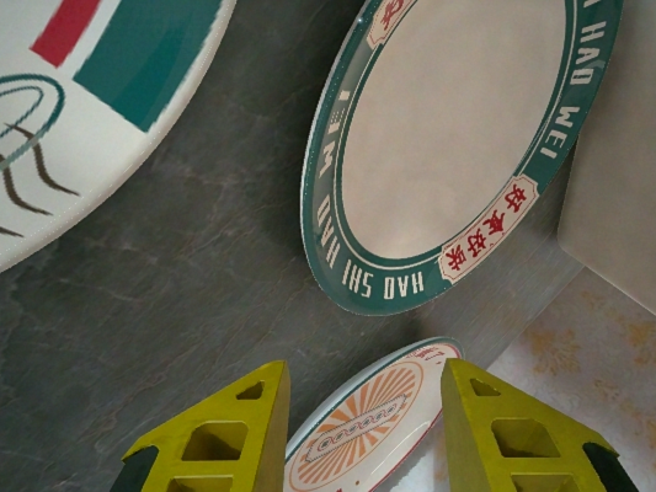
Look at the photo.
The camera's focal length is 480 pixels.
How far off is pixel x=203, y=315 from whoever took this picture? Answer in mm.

179 mm

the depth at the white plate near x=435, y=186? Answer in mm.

214 mm

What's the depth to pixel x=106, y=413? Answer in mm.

176 mm

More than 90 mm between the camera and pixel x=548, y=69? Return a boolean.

true

